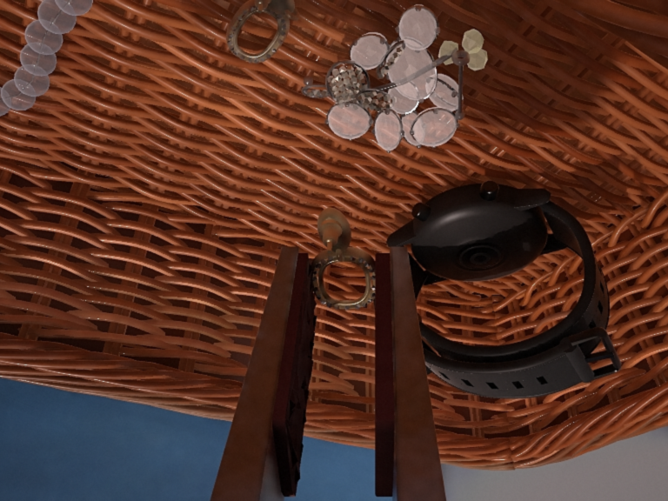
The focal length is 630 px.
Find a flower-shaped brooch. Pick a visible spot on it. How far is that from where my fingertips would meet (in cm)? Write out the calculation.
Where the fingertips would meet: pixel (345, 289), depth ≈ 13.6 cm
Flower-shaped brooch: pixel (388, 130), depth ≈ 16.1 cm
Ahead = object depth - fingertip depth = 16.1 - 13.6 = 2.5 cm
Right of the fingertips ≈ 1.0 cm
Down from the fingertips ≈ -3.9 cm
Straight-line distance = √(ahead² + right² + down²) = √(2.5² + 1.0² + (-3.9)²) = 4.7 cm
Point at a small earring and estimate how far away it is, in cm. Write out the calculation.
Pixel: (263, 6)
Opposite edges: (237, 10), (284, 40)
Size in the image = √((284 - 237)² + (40 - 10)²) = 56 px
Actual size ≈ 1.2 cm
Distance = focal length × actual size / size in the image = 630 × 1.2 / 56 = 13.5 cm
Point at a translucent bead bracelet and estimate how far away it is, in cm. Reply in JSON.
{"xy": [38, 53], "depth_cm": 14.9}
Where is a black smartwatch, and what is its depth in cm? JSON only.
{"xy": [473, 234], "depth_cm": 19.6}
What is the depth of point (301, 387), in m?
0.118
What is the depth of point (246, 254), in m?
0.222
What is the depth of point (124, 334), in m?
0.202
